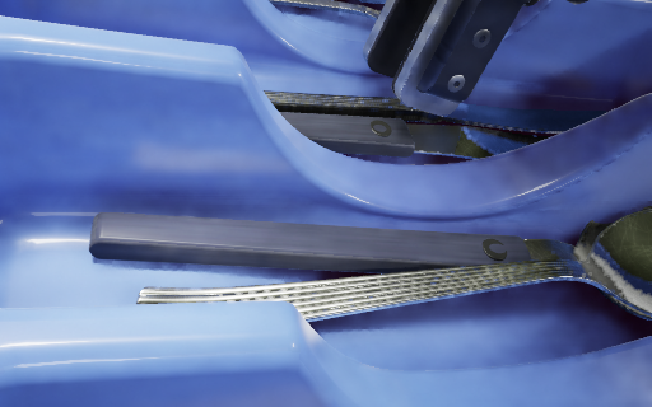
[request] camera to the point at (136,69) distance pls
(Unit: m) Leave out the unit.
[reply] 0.131
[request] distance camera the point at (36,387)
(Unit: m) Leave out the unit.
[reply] 0.083
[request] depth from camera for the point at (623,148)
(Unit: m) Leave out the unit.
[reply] 0.183
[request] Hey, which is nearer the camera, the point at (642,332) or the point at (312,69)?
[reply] point at (642,332)
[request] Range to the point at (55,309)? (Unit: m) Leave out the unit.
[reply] 0.087
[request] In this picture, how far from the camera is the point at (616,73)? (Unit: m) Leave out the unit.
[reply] 0.253
